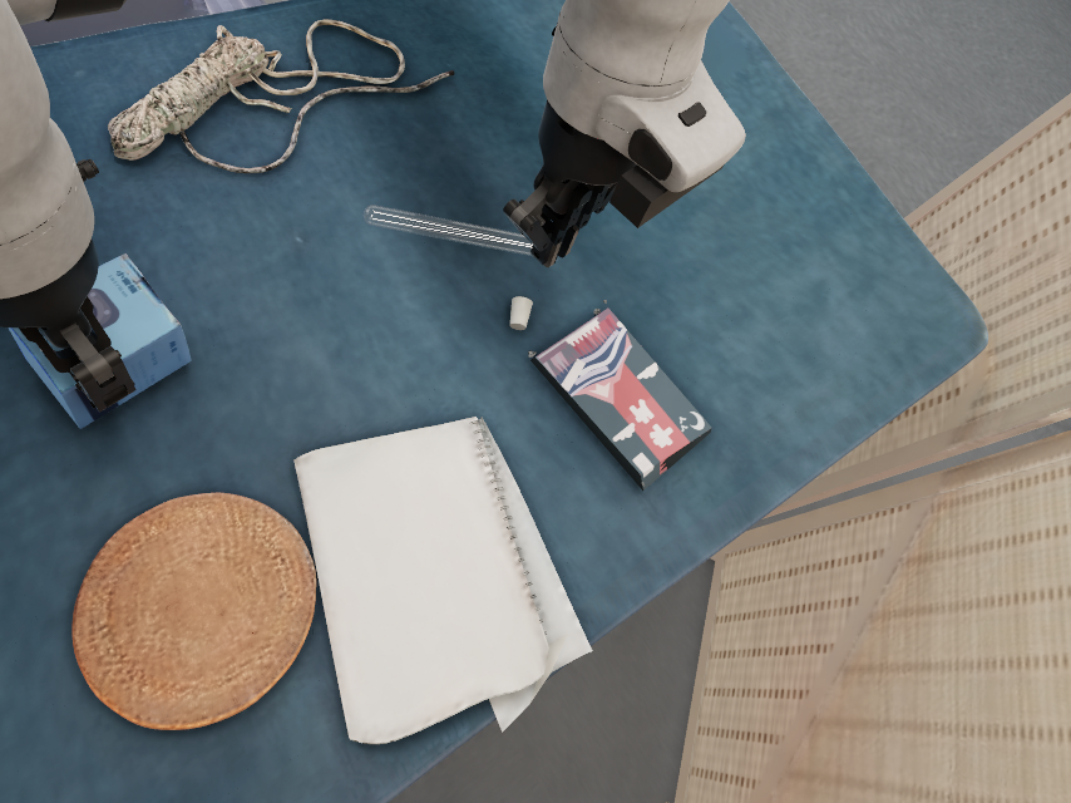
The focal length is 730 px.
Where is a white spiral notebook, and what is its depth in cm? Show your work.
Location: (444, 516)
Edge pixels: (417, 429), (472, 706)
Apparent size = √((472 − 417)² + (706 − 429)²) = 282 px
Physical size ≈ 21.0 cm
Distance from the camera = focal length × physical size / apparent size = 730 × 21.0 / 282 = 54.4 cm
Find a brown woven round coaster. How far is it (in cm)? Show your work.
Location: (159, 646)
Edge pixels: (116, 533), (270, 687)
Apparent size = √((270 − 116)² + (687 − 533)²) = 218 px
Physical size ≈ 15.3 cm
Distance from the camera = focal length × physical size / apparent size = 730 × 15.3 / 218 = 51.2 cm
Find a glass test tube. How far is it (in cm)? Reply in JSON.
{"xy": [482, 233], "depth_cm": 70.5}
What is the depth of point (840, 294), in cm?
83.5
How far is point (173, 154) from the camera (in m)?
0.67
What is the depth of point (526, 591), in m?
0.58
